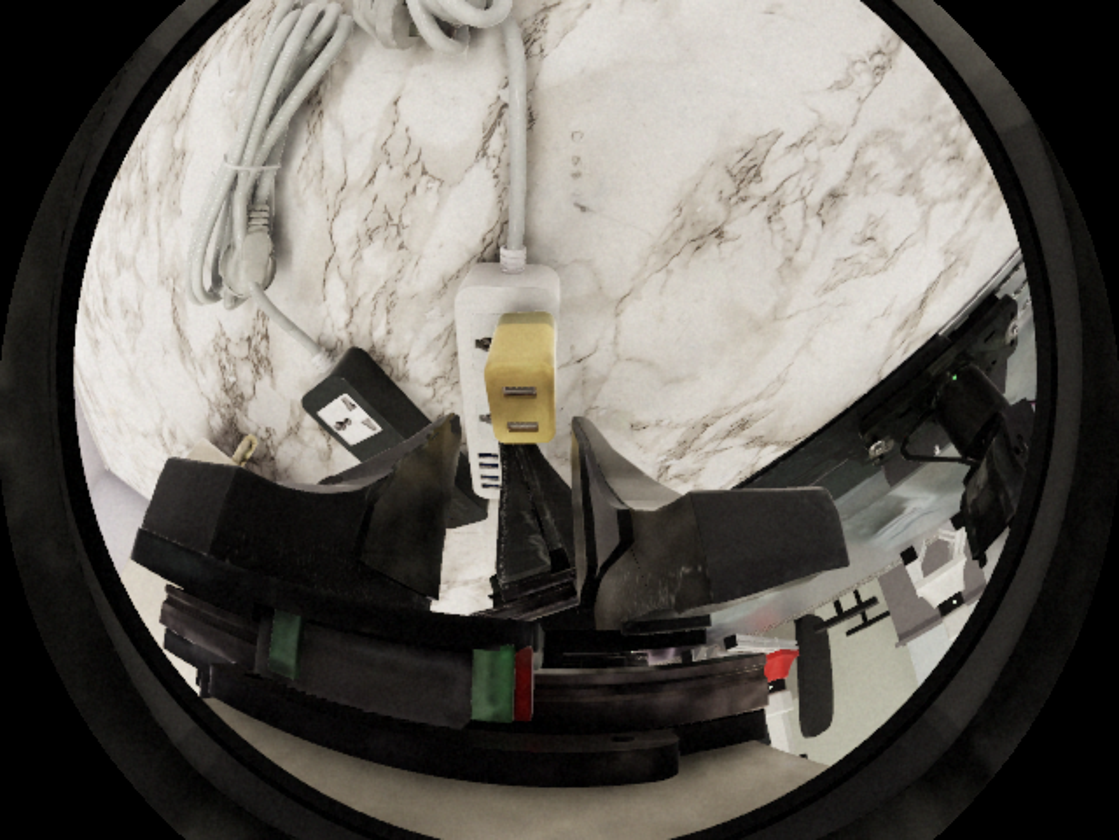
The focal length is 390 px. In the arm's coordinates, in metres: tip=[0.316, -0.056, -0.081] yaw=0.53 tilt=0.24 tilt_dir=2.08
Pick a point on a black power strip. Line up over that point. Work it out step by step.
Black power strip: pixel (338, 408)
Going straight down, the gripper lands at: (518, 405)
Error right in the image ≈ -0.118 m
Error up in the image ≈ -0.045 m
Image right, in the arm's axes = (cos(yaw), sin(yaw)) = (cos(0.53), sin(0.53)) = (0.863, 0.506)
Image up, in the arm's axes = (-sin(yaw), cos(yaw)) = (-0.506, 0.863)
Move = error right * image right + error up * image up = -0.118 * (0.863, 0.506) + (-0.045) * (-0.506, 0.863) = (-0.079, -0.099) m
Goal = tip + move = (0.316, -0.056) + (-0.079, -0.099) = (0.237, -0.155) m
Distance to move = sqrt((-0.079)^2 + (-0.099)^2) = 0.127 m
Already lined up (within 0.02 m)? 0.127 >= 0.02, so no
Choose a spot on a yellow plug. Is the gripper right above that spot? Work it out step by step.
Yellow plug: pixel (527, 354)
Going straight down, the gripper lands at: (518, 405)
Error right in the image ≈ 0.003 m
Error up in the image ≈ 0.018 m
Image right, in the arm's axes = (cos(yaw), sin(yaw)) = (cos(0.53), sin(0.53)) = (0.863, 0.506)
Image up, in the arm's axes = (-sin(yaw), cos(yaw)) = (-0.506, 0.863)
Move = error right * image right + error up * image up = 0.003 * (0.863, 0.506) + 0.018 * (-0.506, 0.863) = (-0.007, 0.017) m
Goal = tip + move = (0.316, -0.056) + (-0.007, 0.017) = (0.309, -0.039) m
Distance to move = sqrt((-0.007)^2 + 0.017^2) = 0.018 m
Lined up (within 0.02 m)? 0.018 < 0.02, so yes
